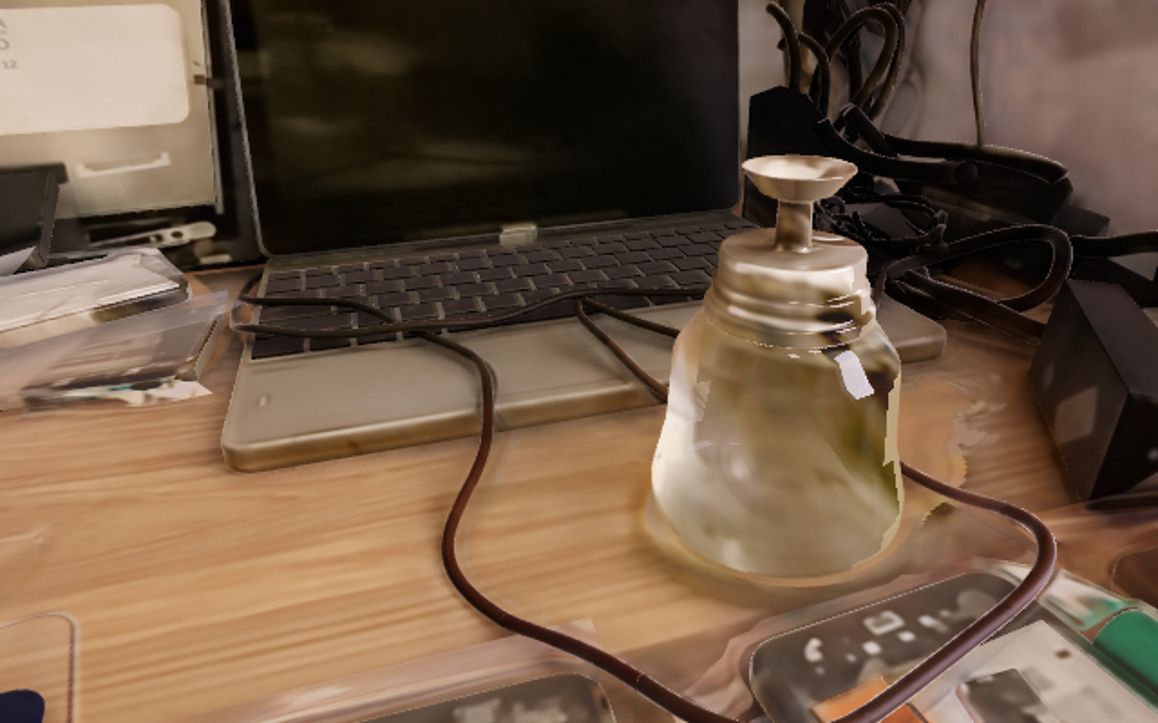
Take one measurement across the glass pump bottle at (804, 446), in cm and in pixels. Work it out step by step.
True span ≈ 6.2 cm
Endpoints: (660, 436), (898, 453)
Span in the image = √((898 − 660)² + (453 − 436)²) = 239 px
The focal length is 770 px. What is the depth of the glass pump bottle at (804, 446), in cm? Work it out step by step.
Distance from the camera = focal length × true span ÷ span in the image = 770 × 6.2 ÷ 239 = 20.0 cm
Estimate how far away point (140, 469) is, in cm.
26.2
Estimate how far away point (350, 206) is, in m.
0.415
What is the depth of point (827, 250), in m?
0.189
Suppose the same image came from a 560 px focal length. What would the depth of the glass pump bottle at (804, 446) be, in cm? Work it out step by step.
Distance from the camera = focal length × true span ÷ span in the image = 560 × 6.2 ÷ 239 = 14.5 cm
